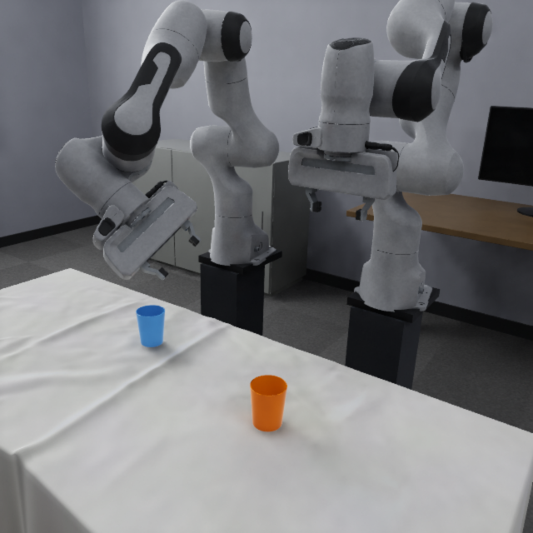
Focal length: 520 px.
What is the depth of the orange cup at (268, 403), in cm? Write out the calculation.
True span ≈ 9.7 cm
Opposite edges: (268, 374), (268, 432)
Span in the image = 432 - 374 = 58 px
Distance from the camera = focal length · true span / span in the image = 520 · 9.7 / 58 = 87.0 cm
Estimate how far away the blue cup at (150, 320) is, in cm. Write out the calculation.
True span ≈ 9.6 cm
Opposite edges: (150, 304), (150, 347)
Span in the image = 347 - 304 = 43 px
Distance from the camera = focal length · true span / span in the image = 520 · 9.6 / 43 = 116.1 cm
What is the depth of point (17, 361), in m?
1.090
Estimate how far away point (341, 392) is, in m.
1.016
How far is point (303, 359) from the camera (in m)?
1.132
